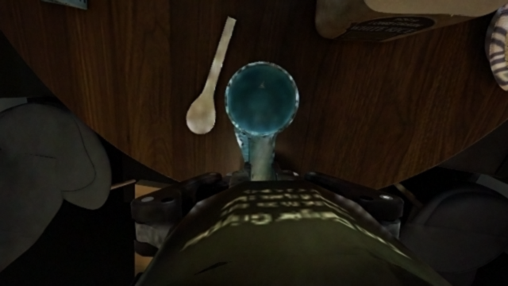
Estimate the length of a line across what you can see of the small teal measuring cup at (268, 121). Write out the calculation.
Real size ~ 5.2 cm
Opposite edges: (231, 121), (291, 121)
Size in pixels = 291 - 231 = 60 px
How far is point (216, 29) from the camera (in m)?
0.237
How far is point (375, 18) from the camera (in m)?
0.153
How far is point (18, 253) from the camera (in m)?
0.966
